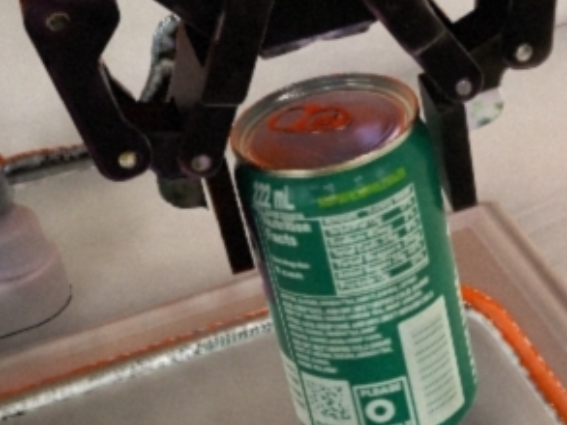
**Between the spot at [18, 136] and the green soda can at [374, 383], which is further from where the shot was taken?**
The spot at [18, 136]

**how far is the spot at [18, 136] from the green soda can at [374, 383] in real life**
0.326 m

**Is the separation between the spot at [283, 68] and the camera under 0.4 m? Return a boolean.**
False

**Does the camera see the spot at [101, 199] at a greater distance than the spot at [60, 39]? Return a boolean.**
True

